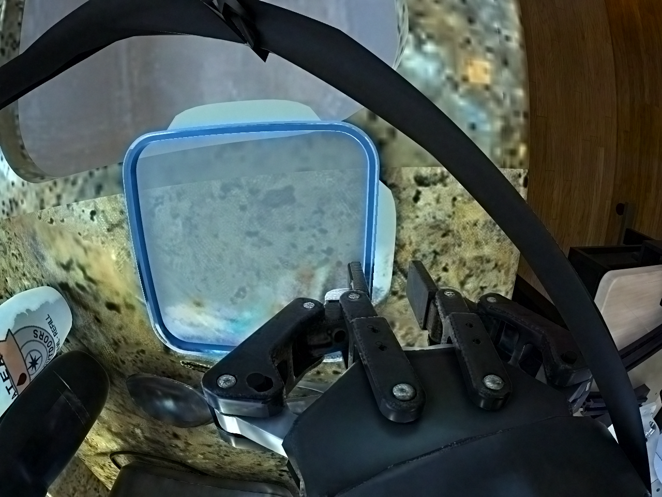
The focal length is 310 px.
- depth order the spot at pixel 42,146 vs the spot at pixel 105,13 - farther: the spot at pixel 42,146
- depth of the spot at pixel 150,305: 21 centimetres
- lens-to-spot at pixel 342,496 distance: 4 centimetres
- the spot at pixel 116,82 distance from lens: 34 centimetres
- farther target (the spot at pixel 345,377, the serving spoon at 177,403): the serving spoon at 177,403
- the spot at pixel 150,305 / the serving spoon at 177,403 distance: 12 centimetres
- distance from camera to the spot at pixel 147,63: 36 centimetres
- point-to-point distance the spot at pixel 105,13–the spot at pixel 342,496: 10 centimetres
